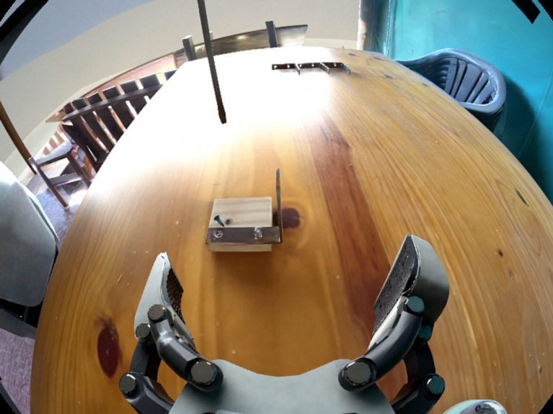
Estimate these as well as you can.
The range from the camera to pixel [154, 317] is 7 cm.
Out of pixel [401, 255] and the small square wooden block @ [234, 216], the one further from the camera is the small square wooden block @ [234, 216].
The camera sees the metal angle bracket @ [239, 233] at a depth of 18 cm.
